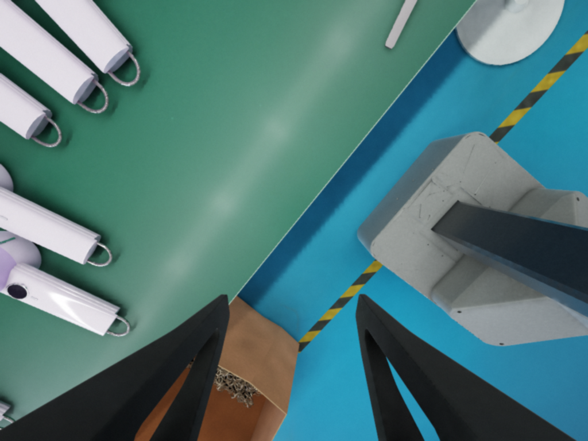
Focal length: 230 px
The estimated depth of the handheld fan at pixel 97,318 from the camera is 282 millimetres.
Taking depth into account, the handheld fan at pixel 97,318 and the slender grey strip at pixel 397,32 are 463 millimetres apart.
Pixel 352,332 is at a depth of 1139 millimetres.
